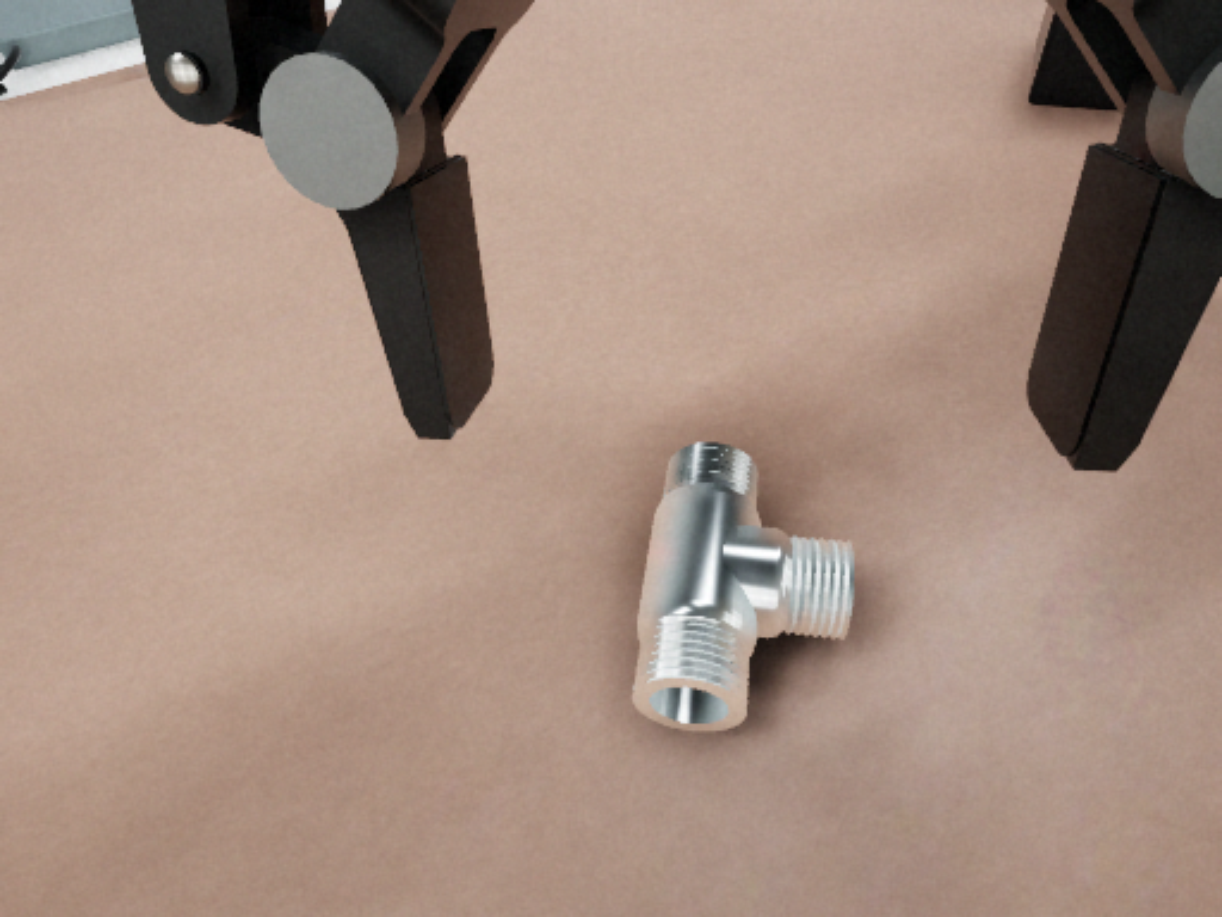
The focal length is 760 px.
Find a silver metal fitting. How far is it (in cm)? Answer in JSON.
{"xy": [729, 583], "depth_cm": 14.0}
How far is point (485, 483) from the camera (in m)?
0.193
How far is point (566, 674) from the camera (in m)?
0.154
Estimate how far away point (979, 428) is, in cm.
19.2
